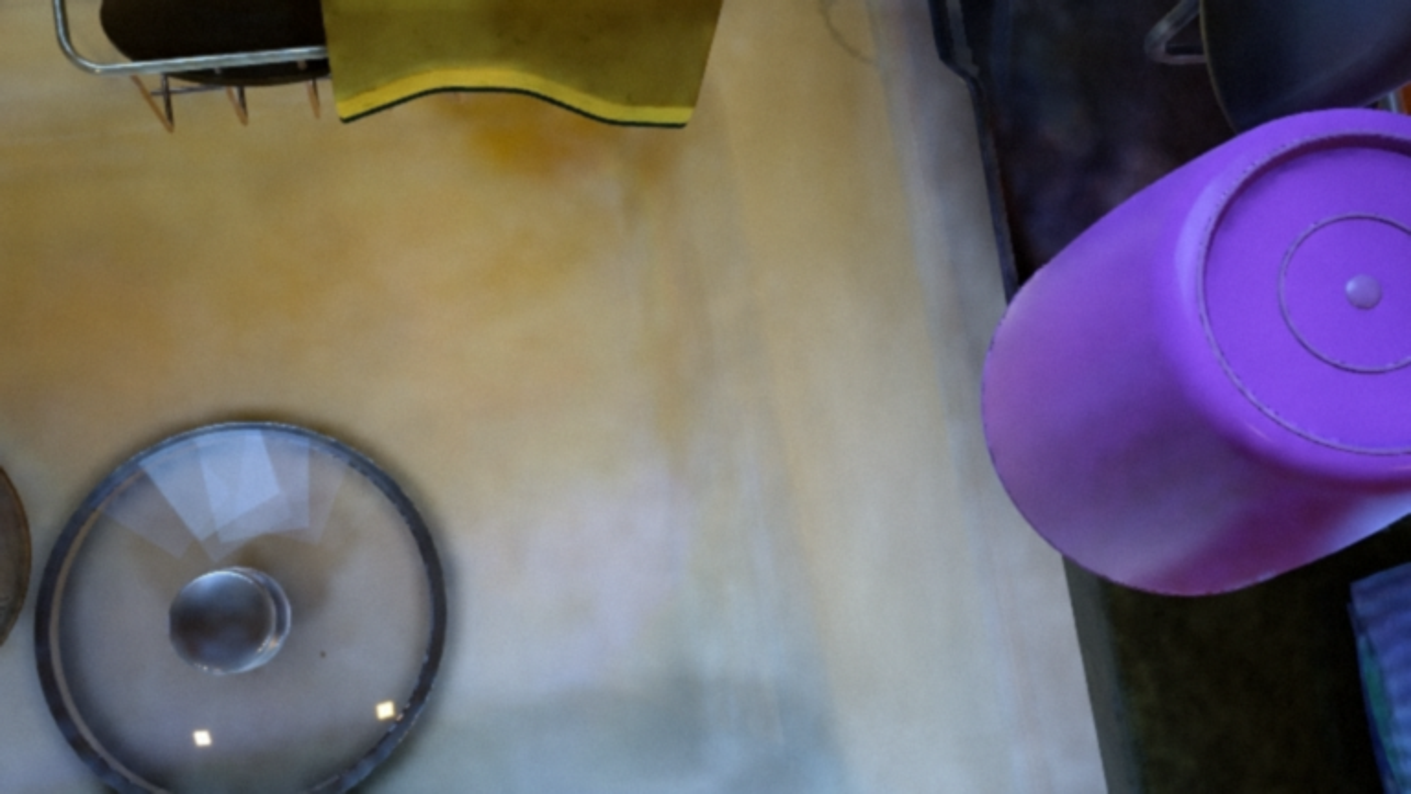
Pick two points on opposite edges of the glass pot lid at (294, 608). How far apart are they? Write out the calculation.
Physical size ≈ 14.6 cm
Edges: (35, 608), (446, 608)
Size in pixels = 446 − 35 = 411 px
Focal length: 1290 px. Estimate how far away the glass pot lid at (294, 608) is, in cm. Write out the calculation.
Distance from the camera = focal length × physical size ÷ size in pixels = 1290 × 14.6 ÷ 411 = 45.8 cm
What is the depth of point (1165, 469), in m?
0.191
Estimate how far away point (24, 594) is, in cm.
47.4
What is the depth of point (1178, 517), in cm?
20.0
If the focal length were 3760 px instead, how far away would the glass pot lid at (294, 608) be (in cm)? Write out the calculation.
Distance from the camera = focal length × physical size ÷ size in pixels = 3760 × 14.6 ÷ 411 = 133.6 cm
